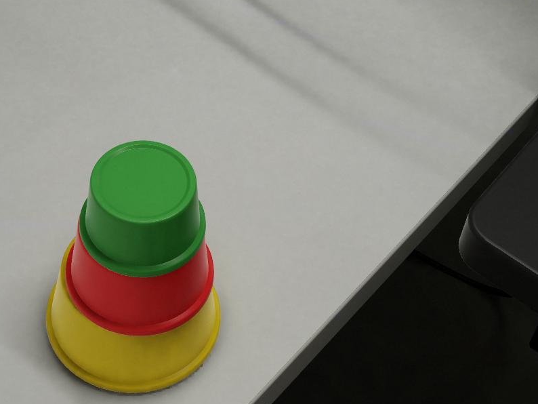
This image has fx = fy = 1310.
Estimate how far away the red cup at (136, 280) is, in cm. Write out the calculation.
True size ~ 6.9 cm
Edges: (65, 268), (209, 294)
Size in the image = sqrt((209 - 65)**2 + (294 - 268)**2) = 146 px
Distance = focal length * true size / size in the image = 1310 * 6.9 / 146 = 61.9 cm
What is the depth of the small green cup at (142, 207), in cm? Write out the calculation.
True size ~ 6.0 cm
Edges: (142, 140), (142, 277)
Size in the image = 277 - 140 = 137 px
Distance = focal length * true size / size in the image = 1310 * 6.0 / 137 = 57.4 cm
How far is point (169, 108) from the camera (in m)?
0.748
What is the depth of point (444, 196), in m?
0.730
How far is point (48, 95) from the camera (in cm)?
74.5
